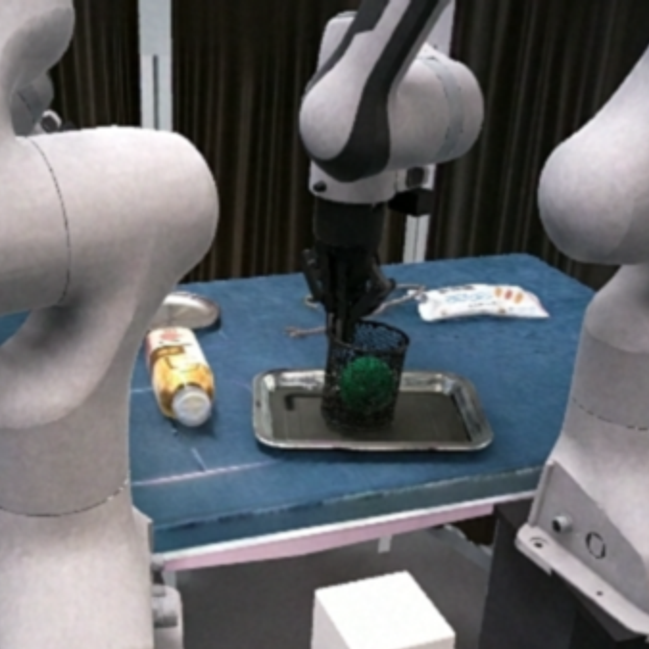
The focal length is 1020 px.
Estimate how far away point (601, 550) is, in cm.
86.8
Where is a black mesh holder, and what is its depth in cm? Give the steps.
Pixel: (333, 406)
Edges: (324, 371), (401, 379)
Apparent size = √((401 − 324)² + (379 − 371)²) = 77 px
Actual size ≈ 8.2 cm
Distance from the camera = focal length × actual size ÷ apparent size = 1020 × 8.2 ÷ 77 = 108.6 cm
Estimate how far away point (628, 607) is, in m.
0.844
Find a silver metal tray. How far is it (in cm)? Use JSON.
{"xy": [298, 425], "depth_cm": 112.1}
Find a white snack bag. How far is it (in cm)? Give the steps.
Pixel: (515, 296)
Edges: (422, 303), (539, 300)
Apparent size = √((539 − 422)² + (303 − 300)²) = 117 px
Actual size ≈ 17.0 cm
Distance from the camera = focal length × actual size ÷ apparent size = 1020 × 17.0 ÷ 117 = 148.2 cm
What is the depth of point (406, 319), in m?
1.399
